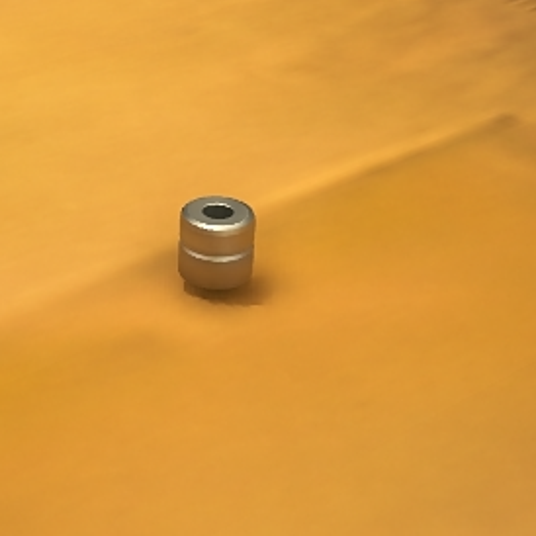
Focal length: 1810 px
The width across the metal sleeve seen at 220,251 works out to 0.01 meters.
